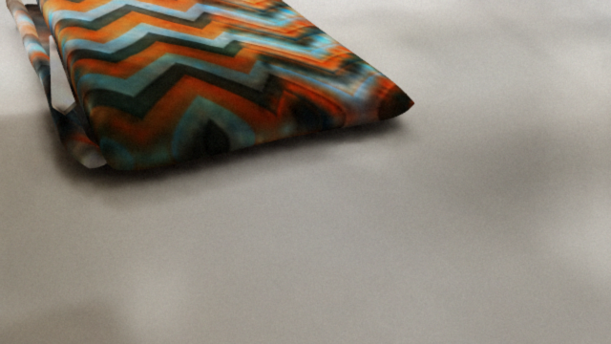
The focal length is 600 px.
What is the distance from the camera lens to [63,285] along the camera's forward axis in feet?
0.334

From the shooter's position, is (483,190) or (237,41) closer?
(483,190)

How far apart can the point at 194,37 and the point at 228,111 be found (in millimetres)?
35

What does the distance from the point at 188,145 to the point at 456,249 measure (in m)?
0.059

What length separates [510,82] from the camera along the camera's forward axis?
189 millimetres

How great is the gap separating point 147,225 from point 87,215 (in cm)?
1.2

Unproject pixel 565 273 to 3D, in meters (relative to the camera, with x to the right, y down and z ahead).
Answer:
(0.050, 0.020, 0.116)

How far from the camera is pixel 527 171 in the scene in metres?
0.146

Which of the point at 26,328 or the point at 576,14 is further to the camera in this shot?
the point at 576,14

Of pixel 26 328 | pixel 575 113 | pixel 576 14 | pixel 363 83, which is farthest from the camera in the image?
pixel 576 14

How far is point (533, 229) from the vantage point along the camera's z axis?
0.127 m

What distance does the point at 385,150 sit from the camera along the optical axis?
0.485 feet

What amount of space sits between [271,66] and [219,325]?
72mm

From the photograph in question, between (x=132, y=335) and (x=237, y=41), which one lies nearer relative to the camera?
(x=132, y=335)

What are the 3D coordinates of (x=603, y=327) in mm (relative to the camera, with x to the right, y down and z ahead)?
(52, 27, 105)

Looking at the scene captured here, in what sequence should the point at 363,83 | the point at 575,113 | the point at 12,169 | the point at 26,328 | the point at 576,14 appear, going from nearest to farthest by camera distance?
1. the point at 26,328
2. the point at 12,169
3. the point at 363,83
4. the point at 575,113
5. the point at 576,14

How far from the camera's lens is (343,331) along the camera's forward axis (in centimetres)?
9.9

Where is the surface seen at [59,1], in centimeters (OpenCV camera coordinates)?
(-6.9, -4.8, 16.9)

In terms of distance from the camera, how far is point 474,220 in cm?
12.8

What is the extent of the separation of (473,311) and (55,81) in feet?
0.334

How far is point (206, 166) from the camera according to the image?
13.5 centimetres

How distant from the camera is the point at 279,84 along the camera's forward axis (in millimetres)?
143

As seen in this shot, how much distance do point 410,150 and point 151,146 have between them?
63mm
